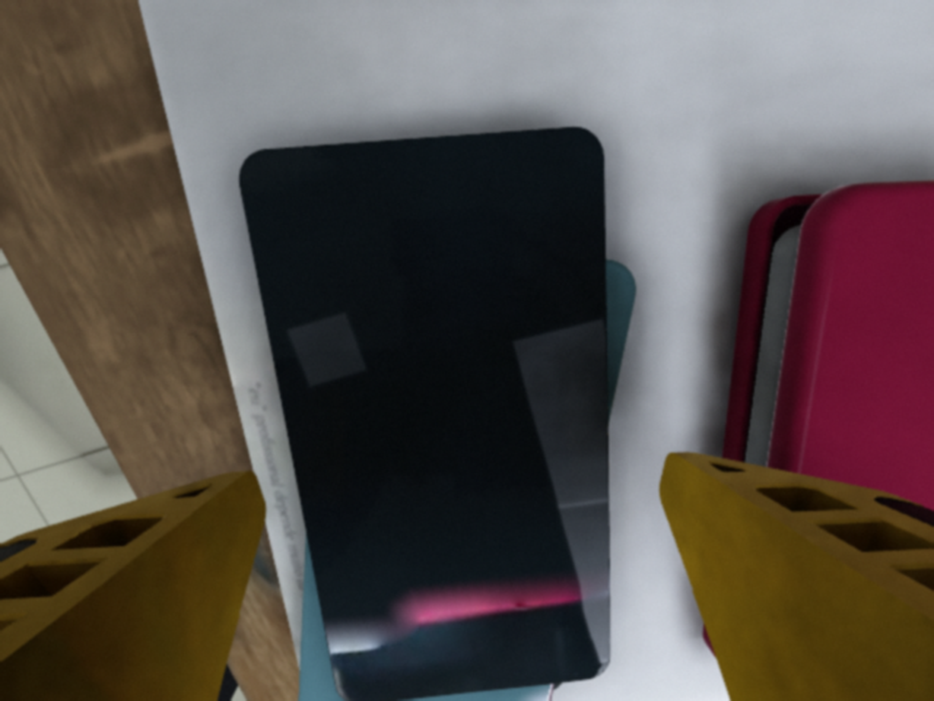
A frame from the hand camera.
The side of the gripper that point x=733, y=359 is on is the right.
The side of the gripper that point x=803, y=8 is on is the right.
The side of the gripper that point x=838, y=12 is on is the right.
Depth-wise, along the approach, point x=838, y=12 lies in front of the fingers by 53 millimetres.
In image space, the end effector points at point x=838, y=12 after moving up.
